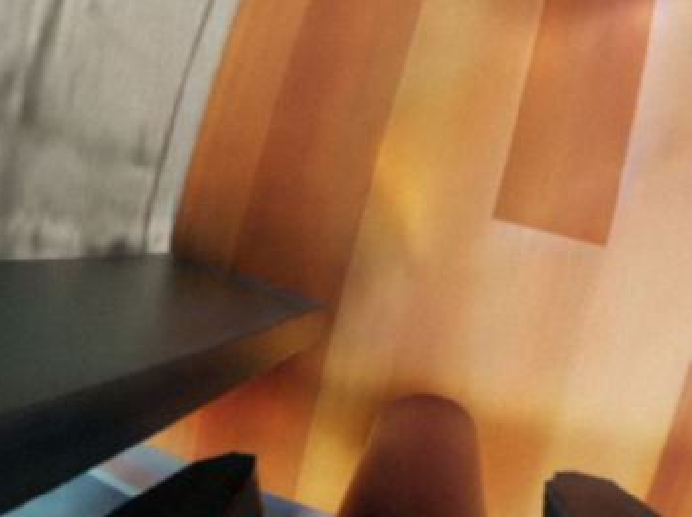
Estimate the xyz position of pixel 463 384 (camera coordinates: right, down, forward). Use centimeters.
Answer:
(2.8, 3.2, 13.9)

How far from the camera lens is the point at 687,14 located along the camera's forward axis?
12.2 cm

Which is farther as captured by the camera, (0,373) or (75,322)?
(75,322)

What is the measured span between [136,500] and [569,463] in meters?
0.105

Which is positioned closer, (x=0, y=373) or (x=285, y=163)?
(x=0, y=373)

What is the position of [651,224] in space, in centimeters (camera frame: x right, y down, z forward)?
(7.5, -0.6, 12.8)

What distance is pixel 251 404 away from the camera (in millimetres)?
150

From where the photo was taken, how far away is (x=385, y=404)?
0.143m

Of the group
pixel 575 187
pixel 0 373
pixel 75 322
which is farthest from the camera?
pixel 575 187

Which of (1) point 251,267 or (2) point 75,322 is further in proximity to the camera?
(1) point 251,267

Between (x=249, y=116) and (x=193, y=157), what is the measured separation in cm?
1.9

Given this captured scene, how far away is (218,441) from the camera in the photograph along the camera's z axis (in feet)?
0.500

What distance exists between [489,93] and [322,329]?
0.236ft

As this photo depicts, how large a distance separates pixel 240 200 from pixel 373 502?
0.284ft

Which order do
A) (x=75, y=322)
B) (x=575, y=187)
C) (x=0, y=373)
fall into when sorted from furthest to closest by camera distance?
1. (x=575, y=187)
2. (x=75, y=322)
3. (x=0, y=373)

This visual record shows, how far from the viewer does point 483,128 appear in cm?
13.4

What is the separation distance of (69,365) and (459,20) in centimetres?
11.9

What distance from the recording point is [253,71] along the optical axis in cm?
14.4

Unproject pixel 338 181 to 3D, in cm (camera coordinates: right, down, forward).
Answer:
(-0.2, -1.9, 14.2)

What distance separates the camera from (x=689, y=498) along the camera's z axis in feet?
0.428

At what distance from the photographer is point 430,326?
5.50 inches

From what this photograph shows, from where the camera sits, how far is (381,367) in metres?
0.143

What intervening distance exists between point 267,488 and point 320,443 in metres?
0.022
